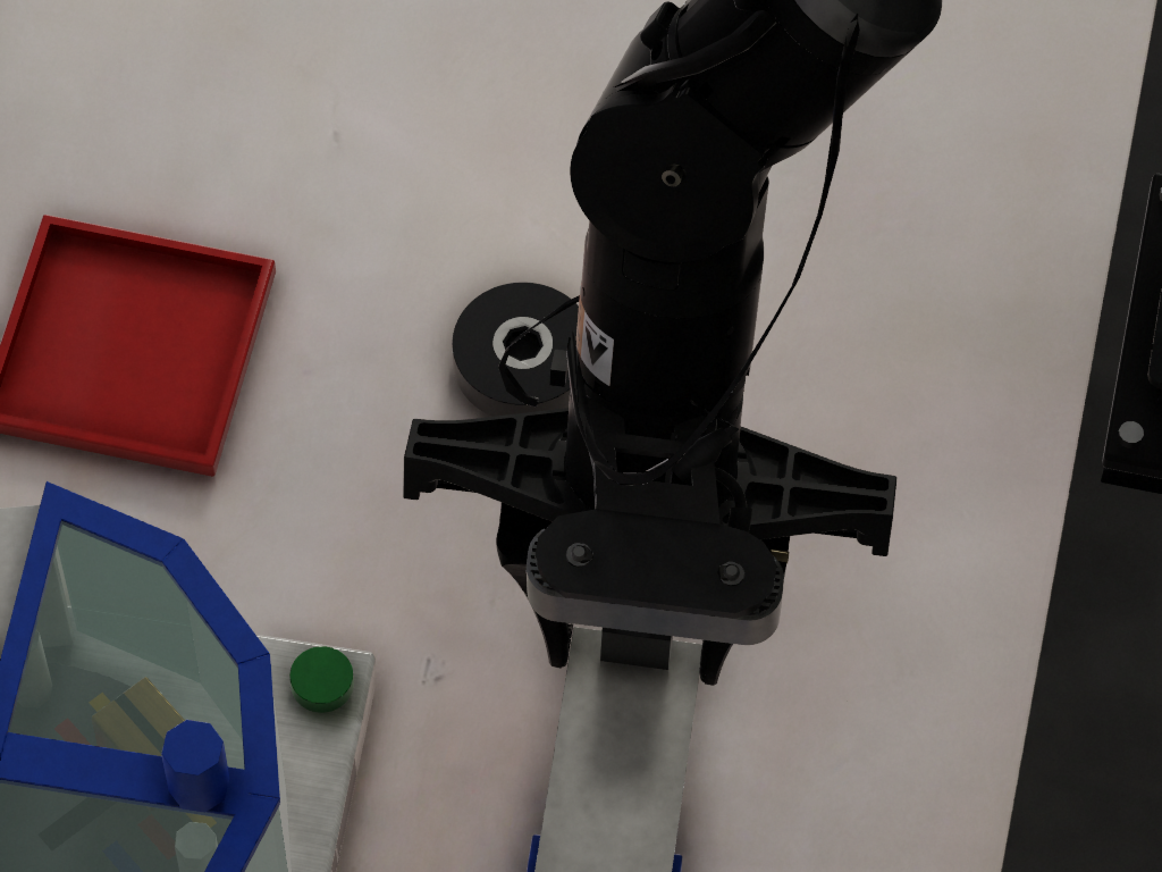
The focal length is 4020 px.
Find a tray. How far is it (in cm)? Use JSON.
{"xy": [139, 348], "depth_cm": 148.9}
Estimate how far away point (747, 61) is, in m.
1.183
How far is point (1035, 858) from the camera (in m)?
2.208
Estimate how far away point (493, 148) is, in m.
1.536
